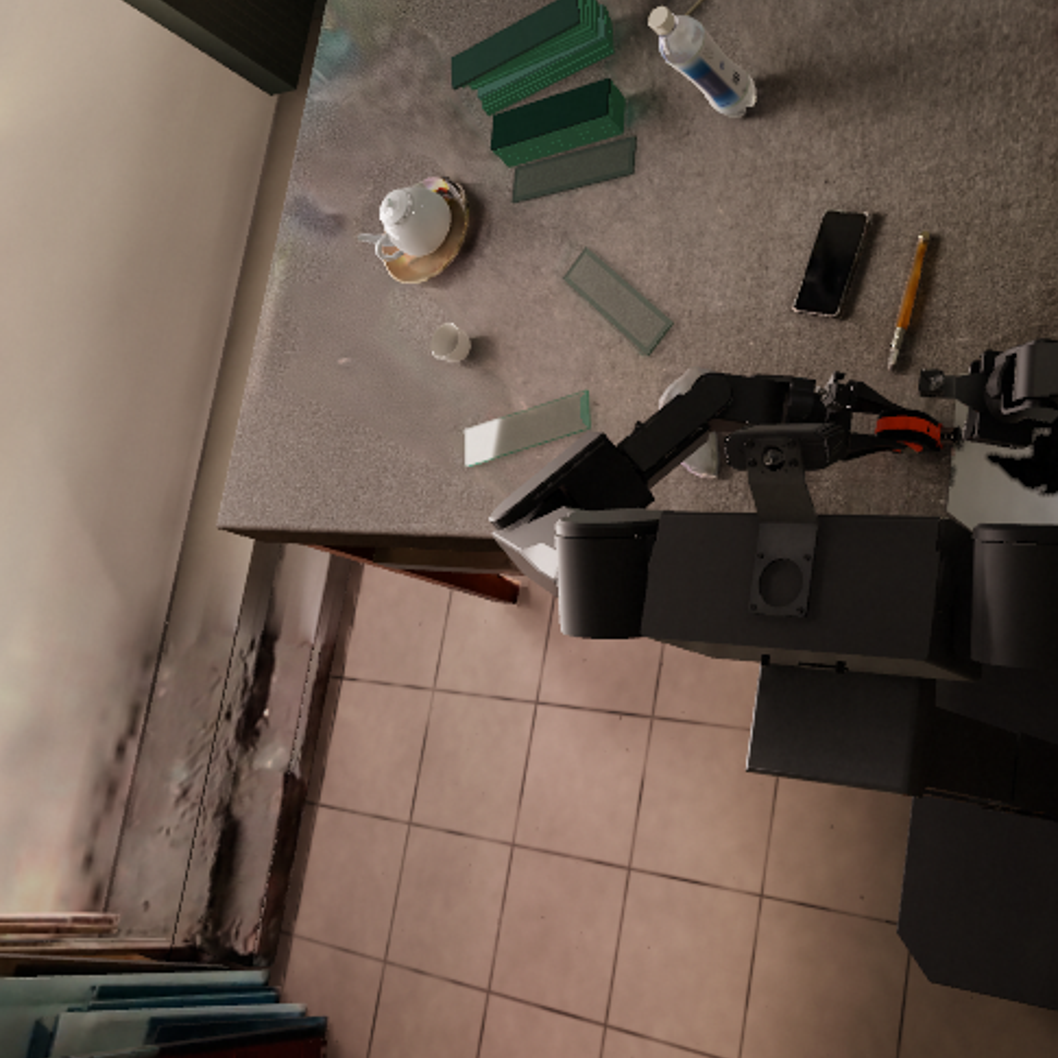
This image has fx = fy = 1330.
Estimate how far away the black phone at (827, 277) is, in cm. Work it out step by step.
Actual span ≈ 14.7 cm
Opposite edges: (815, 316), (850, 211)
Span in pixels = √((850 - 815)² + (316 - 211)²) = 111 px
Distance from the camera = focal length × actual span / span in pixels = 1330 × 14.7 / 111 = 176.1 cm
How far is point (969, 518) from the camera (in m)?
1.576
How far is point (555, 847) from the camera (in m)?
2.724
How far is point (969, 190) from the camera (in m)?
1.677
